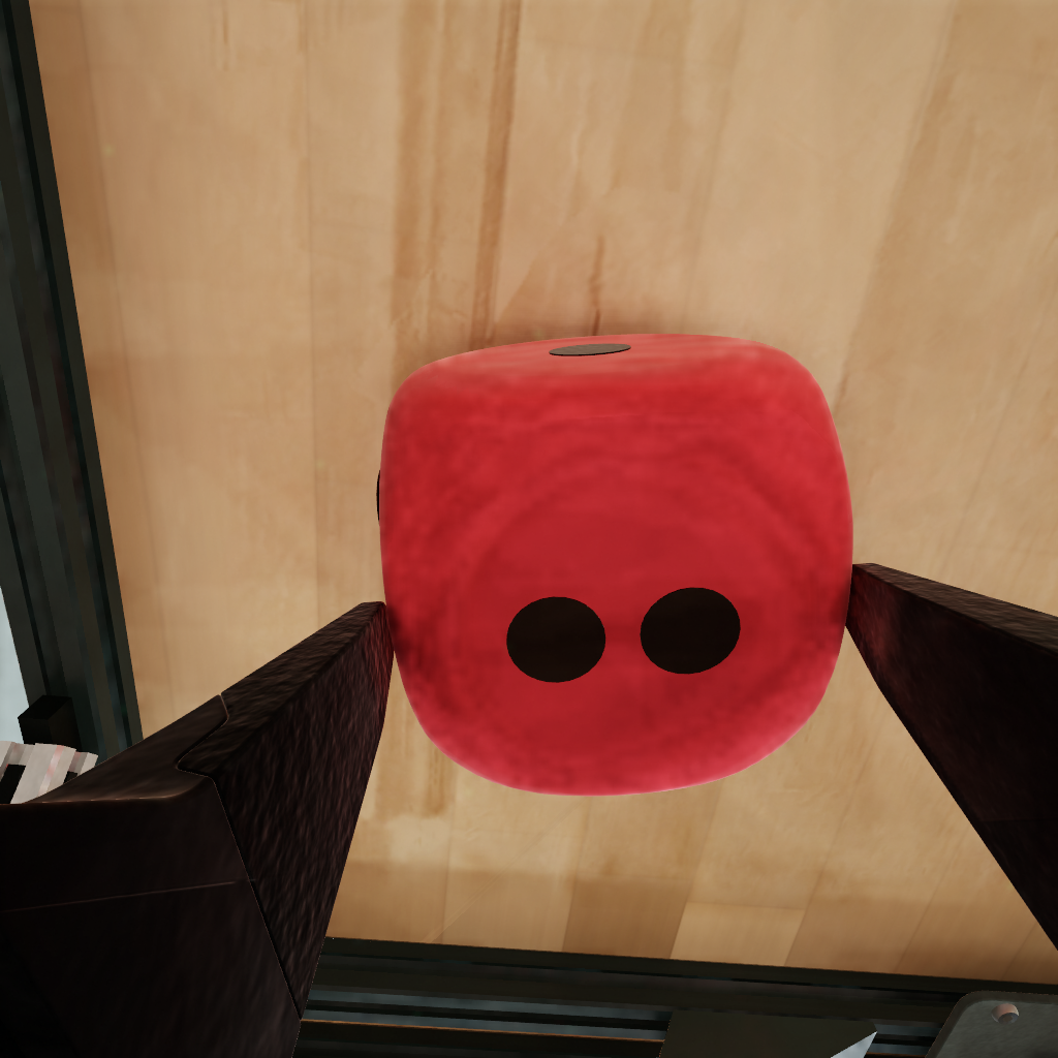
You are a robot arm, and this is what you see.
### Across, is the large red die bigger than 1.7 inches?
Yes.

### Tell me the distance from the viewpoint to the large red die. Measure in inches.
3.8

